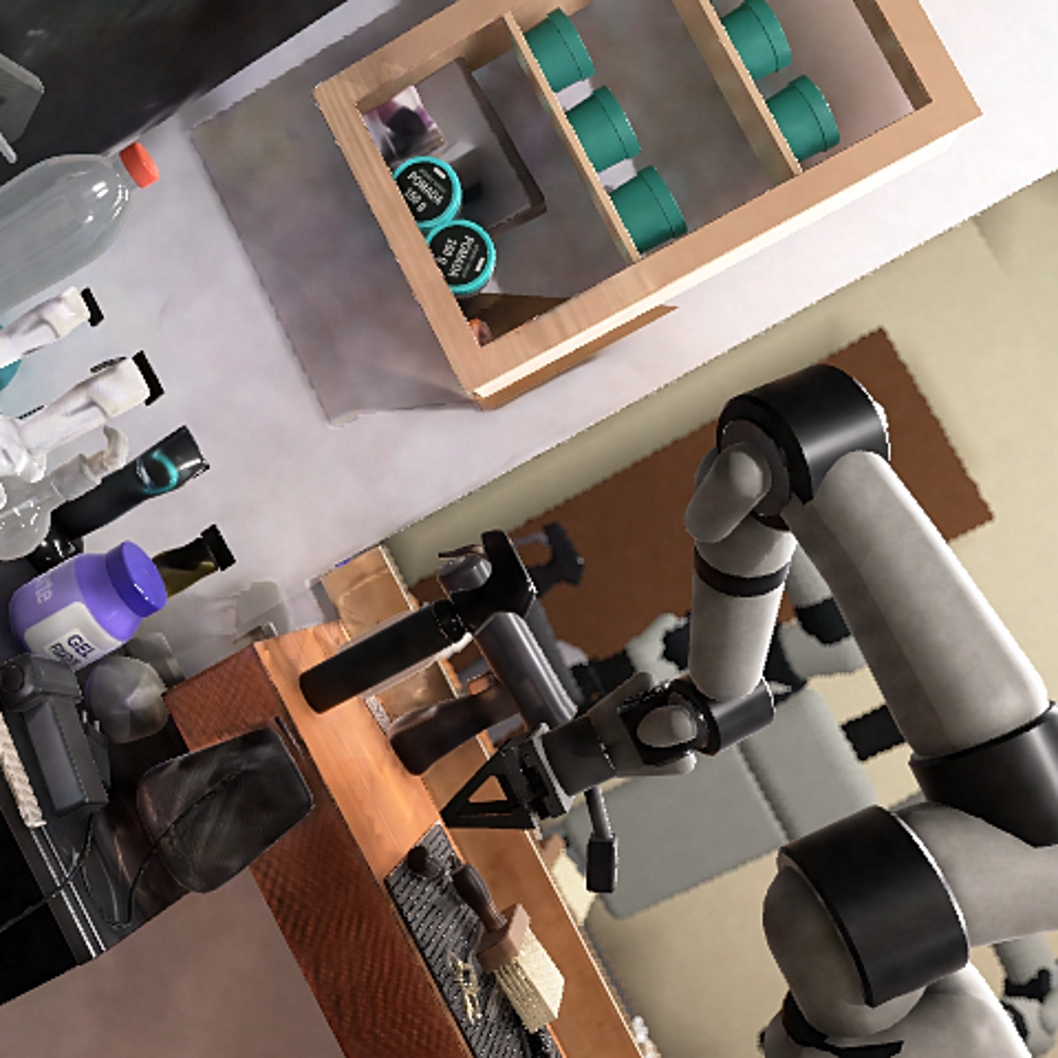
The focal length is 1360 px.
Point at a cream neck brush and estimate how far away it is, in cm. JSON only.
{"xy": [527, 962], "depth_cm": 123.5}
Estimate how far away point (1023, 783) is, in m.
0.717
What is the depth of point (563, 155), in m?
1.394
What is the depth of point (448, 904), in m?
1.235
